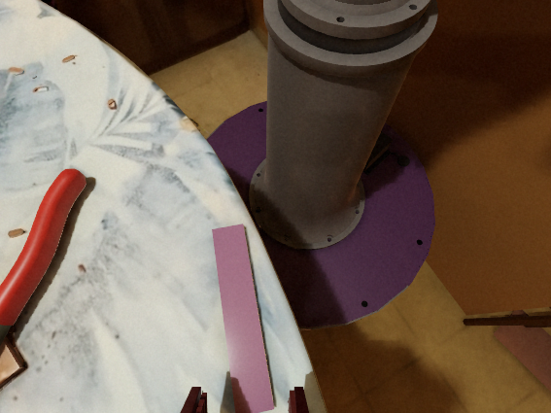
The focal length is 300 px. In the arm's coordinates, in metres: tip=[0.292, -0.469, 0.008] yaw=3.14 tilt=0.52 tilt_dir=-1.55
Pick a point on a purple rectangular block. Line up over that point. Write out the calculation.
Purple rectangular block: at (241, 321)
Spot straight below the gripper: (252, 398)
Offset right in the picture ≈ -0.006 m
Offset up in the picture ≈ 0.038 m
Picture right, in the arm's axes = (cos(yaw), sin(yaw)) = (cos(3.14), sin(3.14)) = (-1.000, 0.002)
Picture up, in the arm's axes = (-sin(yaw), cos(yaw)) = (-0.002, -1.000)
Move = offset right × picture right + offset up × picture up = -0.006 × (-1.000, 0.002) + 0.038 × (-0.002, -1.000) = (0.006, -0.038) m
Goal = tip + move = (0.292, -0.469) + (0.006, -0.038) = (0.298, -0.507) m
Length of the move = √(0.006² + (-0.038)²) = 0.038 m
Lined up before the move (within 0.02 m)? 0.038 ≥ 0.02, so no
